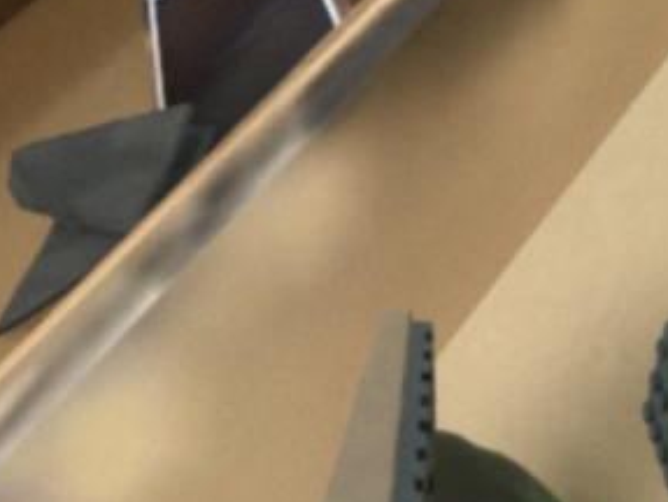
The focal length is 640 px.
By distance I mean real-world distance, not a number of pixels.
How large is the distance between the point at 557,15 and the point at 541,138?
0.028 metres

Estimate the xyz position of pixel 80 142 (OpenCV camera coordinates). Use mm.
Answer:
(-80, -34, 236)

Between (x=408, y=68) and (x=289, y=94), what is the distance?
0.87 inches

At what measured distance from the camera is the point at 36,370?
0.107 m

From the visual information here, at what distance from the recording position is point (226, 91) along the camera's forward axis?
23.7cm

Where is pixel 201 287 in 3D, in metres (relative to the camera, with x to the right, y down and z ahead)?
(-0.020, 0.006, 0.109)

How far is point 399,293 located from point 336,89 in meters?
0.046

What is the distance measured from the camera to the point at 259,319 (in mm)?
118

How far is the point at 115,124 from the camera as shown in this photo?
229mm

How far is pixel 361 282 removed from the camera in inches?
5.18

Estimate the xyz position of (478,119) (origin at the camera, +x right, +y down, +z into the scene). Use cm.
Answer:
(3.2, -2.8, 13.7)

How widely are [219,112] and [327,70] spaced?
11.6 cm

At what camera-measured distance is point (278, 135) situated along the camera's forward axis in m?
0.116

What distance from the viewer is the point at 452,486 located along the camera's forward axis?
1.912ft

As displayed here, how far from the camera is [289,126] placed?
0.116 metres

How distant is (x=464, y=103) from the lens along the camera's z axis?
0.436 feet
